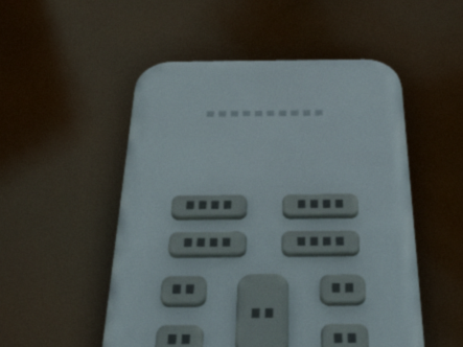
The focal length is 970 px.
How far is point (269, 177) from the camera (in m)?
0.184
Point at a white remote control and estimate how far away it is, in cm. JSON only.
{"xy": [272, 280], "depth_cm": 16.9}
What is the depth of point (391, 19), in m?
0.229
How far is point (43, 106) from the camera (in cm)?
21.6
